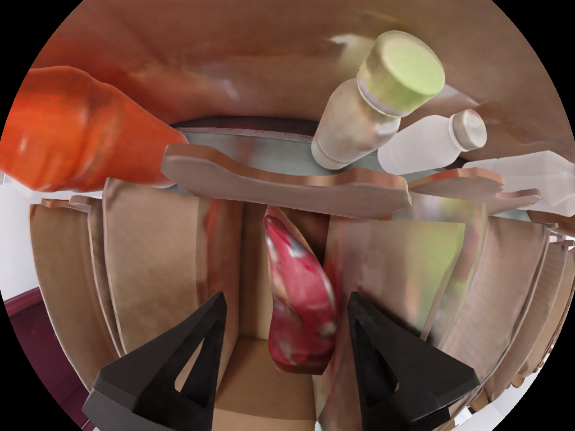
How far is the spot at pixel (93, 150) located from the green capped bottle at (352, 126) (centimetres)?
16.9 centimeters
How far is the red snack pack at (307, 347) from me, looking through this camera (centimetres)?
14.7 centimeters
Given the green capped bottle at (352, 126) and the spot at pixel (177, 108), return the one closer to the camera.
The green capped bottle at (352, 126)
For the log: distance between the spot at pixel (351, 101) and the red snack pack at (307, 347) (centimetres)?
18.3 centimeters
Please tell me whether the spot at pixel (194, 31) or the spot at pixel (199, 134) is farther from the camera.
The spot at pixel (199, 134)
